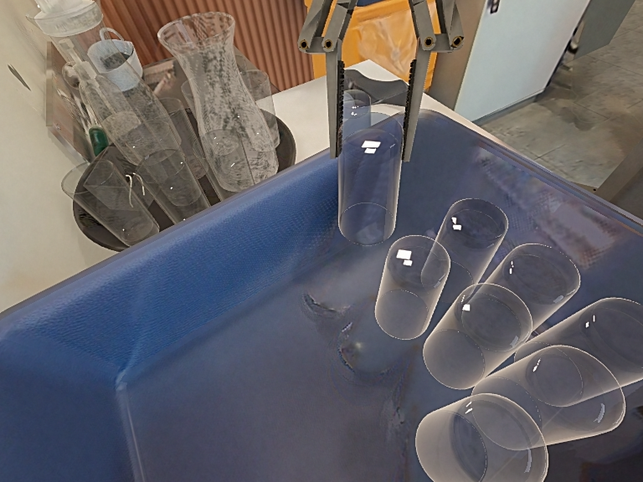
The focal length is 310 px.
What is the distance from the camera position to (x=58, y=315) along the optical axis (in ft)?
0.896

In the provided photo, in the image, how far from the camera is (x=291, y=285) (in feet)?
1.312

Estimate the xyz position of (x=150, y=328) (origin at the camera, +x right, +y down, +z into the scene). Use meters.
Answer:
(-0.186, 0.095, 0.333)

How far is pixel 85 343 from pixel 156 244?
0.411 feet

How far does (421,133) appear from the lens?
0.381 metres

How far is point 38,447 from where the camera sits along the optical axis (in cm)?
23.2

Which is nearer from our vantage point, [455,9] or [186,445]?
[455,9]

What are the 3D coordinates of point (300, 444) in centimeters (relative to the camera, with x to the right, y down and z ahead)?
(-2.0, 19.7, 29.7)

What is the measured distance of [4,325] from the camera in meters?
0.253

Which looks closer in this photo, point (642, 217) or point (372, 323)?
point (372, 323)

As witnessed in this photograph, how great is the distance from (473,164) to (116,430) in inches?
18.22

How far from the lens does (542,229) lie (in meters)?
0.306

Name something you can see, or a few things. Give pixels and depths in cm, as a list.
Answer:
- tall glass (235, 179): 40.7 cm
- mottled open carafe (203, 69): 35.9 cm

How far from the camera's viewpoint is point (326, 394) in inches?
12.62

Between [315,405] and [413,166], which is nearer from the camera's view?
[315,405]

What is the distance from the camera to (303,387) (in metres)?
0.326

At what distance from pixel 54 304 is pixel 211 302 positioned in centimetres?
13.9

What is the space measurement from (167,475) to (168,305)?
6.28 inches
